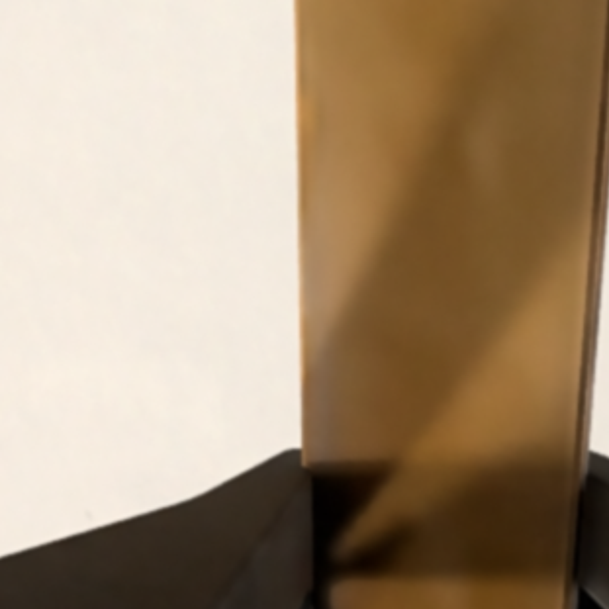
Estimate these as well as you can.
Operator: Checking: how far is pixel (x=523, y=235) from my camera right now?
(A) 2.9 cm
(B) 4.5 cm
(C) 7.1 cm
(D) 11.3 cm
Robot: D
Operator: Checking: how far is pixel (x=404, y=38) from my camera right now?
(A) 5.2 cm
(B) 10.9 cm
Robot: B
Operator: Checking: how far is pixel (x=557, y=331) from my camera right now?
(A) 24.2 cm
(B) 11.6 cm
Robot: B
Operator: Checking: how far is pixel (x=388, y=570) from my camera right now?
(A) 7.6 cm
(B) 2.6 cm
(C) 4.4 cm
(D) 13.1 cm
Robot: D
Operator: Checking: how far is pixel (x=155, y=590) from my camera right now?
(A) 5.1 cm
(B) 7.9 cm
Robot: B
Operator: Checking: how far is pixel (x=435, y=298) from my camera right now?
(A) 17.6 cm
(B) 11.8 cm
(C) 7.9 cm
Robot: B
